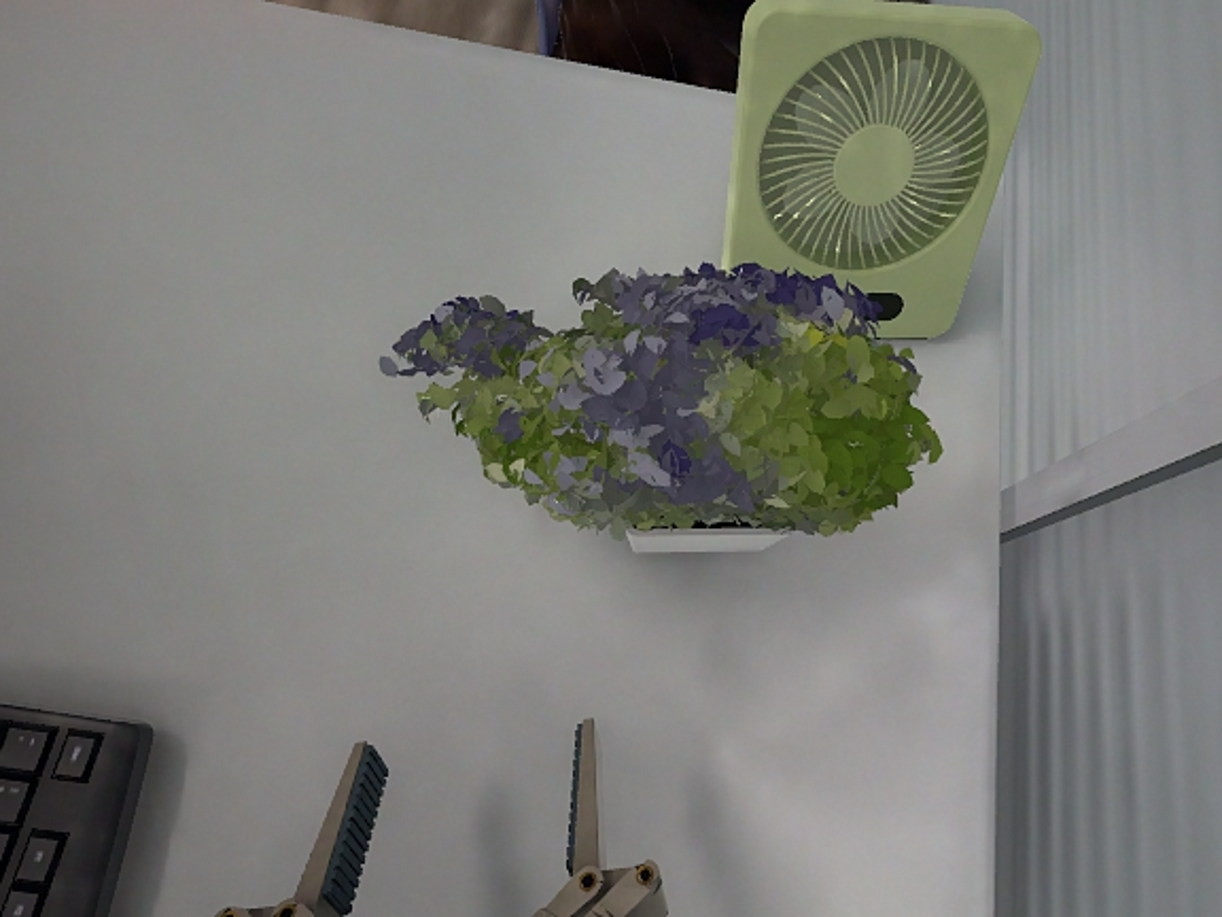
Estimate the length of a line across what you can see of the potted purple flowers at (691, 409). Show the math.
Real size ~ 19.0 cm
Endpoints: (454, 426), (918, 393)
Size in the image = sqrt((918 - 454)**2 + (426 - 393)**2) = 465 px
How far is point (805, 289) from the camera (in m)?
0.279
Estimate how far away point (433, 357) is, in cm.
31.6
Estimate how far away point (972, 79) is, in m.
0.354
